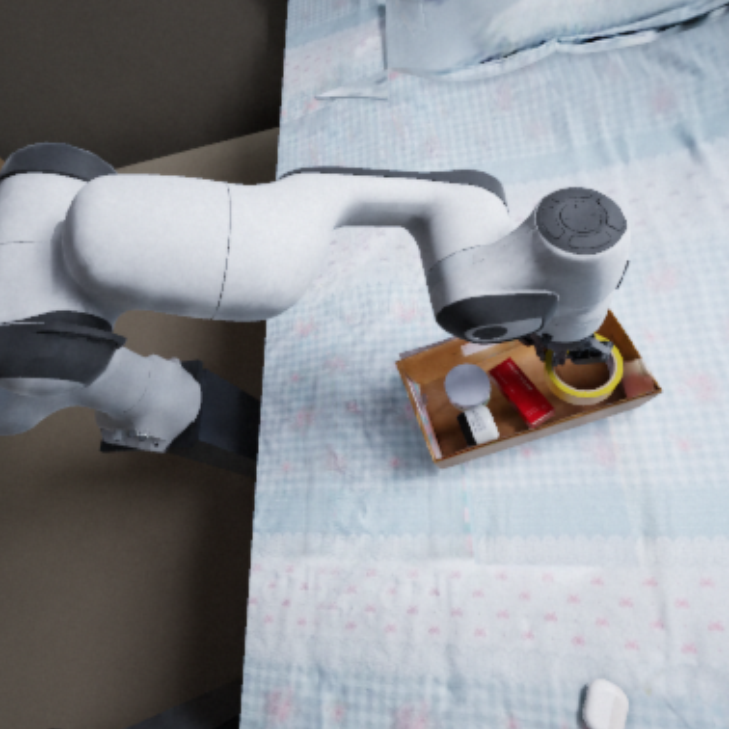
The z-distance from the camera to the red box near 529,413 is 0.768 metres.
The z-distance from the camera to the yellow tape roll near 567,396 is 0.714 metres.
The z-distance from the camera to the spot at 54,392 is 0.390 metres.
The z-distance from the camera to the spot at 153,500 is 1.505 metres.
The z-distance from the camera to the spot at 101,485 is 1.567 metres.
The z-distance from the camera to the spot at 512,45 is 0.994 metres.
